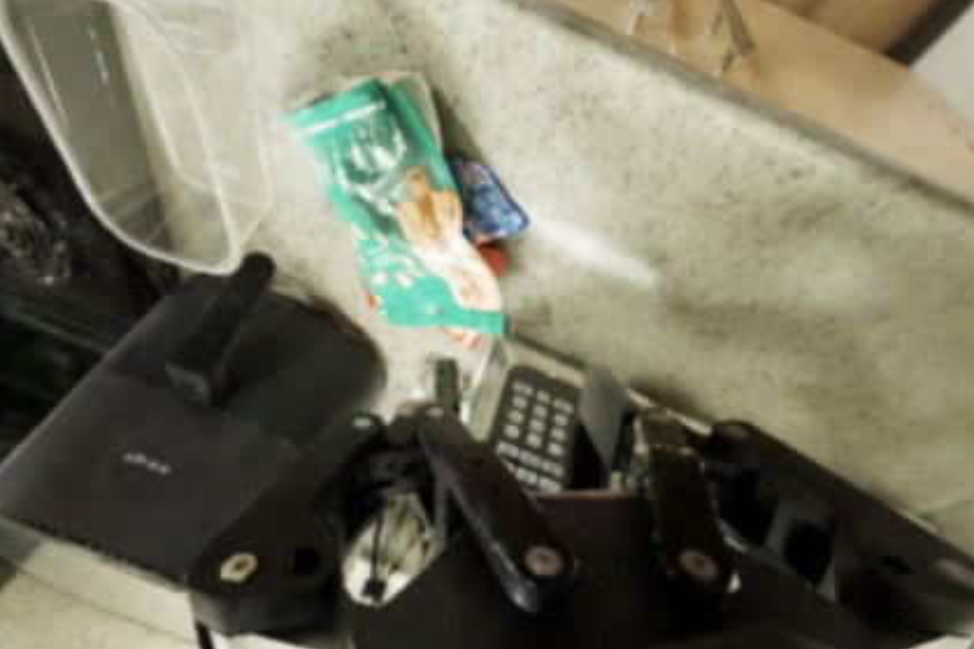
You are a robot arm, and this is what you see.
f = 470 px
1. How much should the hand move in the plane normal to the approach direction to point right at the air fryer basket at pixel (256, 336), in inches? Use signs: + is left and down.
8, 3
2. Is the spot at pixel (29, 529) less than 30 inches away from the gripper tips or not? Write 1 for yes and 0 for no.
1
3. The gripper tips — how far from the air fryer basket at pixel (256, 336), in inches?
14
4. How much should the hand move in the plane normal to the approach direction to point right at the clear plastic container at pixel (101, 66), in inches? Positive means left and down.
11, -5
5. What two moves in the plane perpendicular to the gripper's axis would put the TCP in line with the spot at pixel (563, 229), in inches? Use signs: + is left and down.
-3, -1
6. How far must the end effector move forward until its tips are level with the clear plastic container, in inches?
10
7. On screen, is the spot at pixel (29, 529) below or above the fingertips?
below
